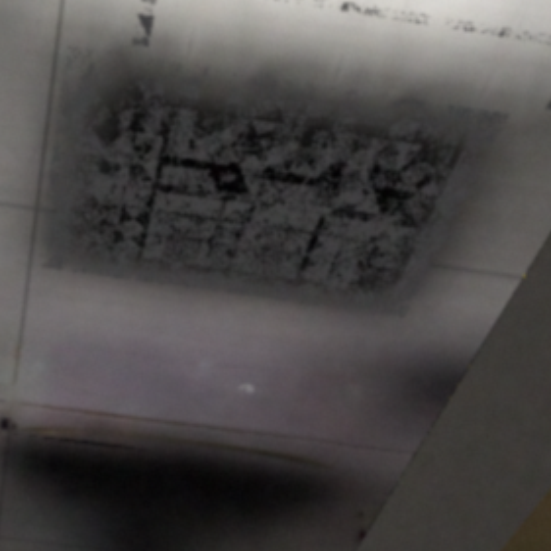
Input: Could you check if the spot at (322, 236) is closer to the camera than 39 cm?
Output: No.
Input: In terms of depth, which comes first from the camera: the spot at (342, 150) or the spot at (453, 406)?
Output: The spot at (342, 150).
Input: Depth of the spot at (506, 418) from the viewer? Report lengths in centimetres.
Output: 116.8 cm.
Input: Which is closer: the spot at (538, 522), the spot at (532, 371)?
Output: The spot at (532, 371).
Input: Camera-to-spot at (346, 299) range? Report lengths in centimetres.
Output: 101.4 cm.
